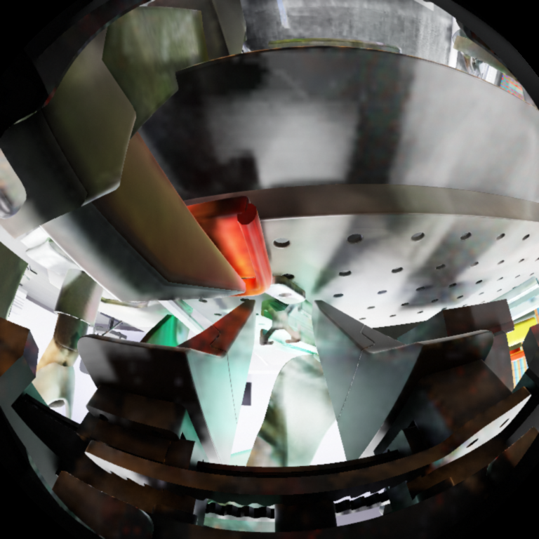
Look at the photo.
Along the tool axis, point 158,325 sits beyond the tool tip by 4.1 centimetres.
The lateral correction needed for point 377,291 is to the right.
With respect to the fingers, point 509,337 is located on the right.
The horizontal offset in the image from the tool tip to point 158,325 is 9.5 centimetres left.
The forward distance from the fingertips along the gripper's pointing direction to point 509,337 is 3.5 centimetres.
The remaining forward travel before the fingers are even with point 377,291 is 0.7 centimetres.
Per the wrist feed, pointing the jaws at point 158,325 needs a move down.
